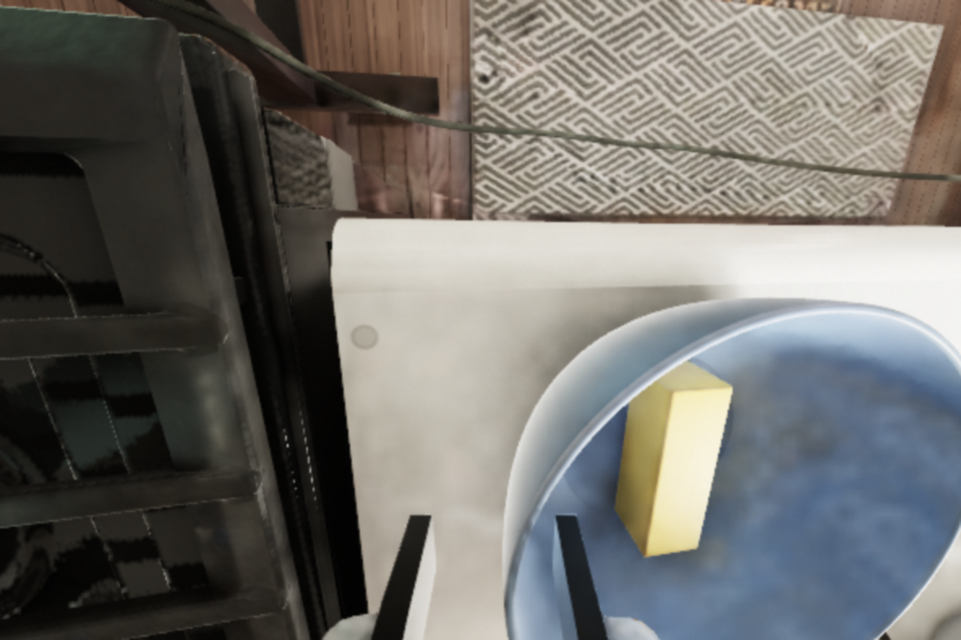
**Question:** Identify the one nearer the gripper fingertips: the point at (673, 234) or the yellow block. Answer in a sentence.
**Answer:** It would be the yellow block.

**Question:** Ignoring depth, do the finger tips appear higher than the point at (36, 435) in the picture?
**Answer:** No.

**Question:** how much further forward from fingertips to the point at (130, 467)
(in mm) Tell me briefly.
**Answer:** 26 mm ahead.

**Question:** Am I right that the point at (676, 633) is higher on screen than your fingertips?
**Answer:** No.

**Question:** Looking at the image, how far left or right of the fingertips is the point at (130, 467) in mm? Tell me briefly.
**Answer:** Close to 140 mm to the left.

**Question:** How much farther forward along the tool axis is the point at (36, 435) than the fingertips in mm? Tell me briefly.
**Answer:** 45 mm.

